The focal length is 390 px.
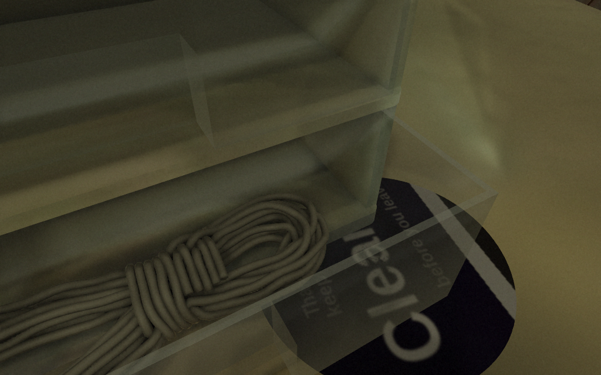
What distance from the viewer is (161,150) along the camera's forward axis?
12.2cm

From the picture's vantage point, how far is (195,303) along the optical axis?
14.1 cm

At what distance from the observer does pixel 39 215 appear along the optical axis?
10.5 centimetres

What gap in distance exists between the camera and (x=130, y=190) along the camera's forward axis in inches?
4.52

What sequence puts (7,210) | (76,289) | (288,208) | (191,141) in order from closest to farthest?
(7,210) → (191,141) → (76,289) → (288,208)

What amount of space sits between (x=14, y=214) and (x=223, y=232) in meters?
0.077

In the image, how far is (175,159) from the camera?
0.119 meters

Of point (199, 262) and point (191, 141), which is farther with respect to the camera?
point (199, 262)

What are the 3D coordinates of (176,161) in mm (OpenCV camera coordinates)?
(-37, -8, 118)

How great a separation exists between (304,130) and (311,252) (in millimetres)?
52

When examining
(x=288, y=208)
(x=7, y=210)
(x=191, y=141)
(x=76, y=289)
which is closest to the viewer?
(x=7, y=210)

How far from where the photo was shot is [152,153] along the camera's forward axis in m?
0.121

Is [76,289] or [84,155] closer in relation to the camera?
[84,155]

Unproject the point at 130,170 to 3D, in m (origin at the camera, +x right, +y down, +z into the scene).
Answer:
(-0.050, -0.005, 0.115)

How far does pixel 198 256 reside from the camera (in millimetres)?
150

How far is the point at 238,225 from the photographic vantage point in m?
0.170

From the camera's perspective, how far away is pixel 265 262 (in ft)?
0.505

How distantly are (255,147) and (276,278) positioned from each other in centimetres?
5.3

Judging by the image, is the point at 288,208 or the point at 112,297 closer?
the point at 112,297

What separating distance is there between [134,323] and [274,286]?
50 mm

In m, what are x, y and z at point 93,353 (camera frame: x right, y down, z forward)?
(-0.067, 0.053, 0.126)

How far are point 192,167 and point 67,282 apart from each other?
71 mm
